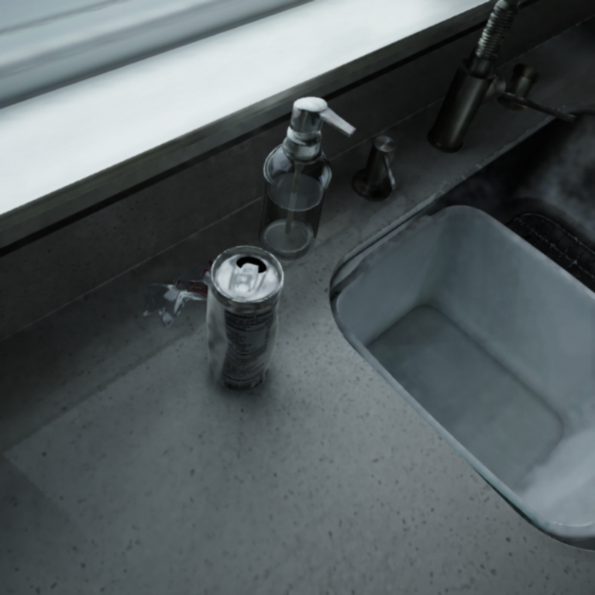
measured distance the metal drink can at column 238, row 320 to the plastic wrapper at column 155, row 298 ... 179 mm
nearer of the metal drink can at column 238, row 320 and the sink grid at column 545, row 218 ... the metal drink can
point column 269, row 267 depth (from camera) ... 405 mm
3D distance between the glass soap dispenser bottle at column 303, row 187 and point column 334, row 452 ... 251 mm
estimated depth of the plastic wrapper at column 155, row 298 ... 541 mm
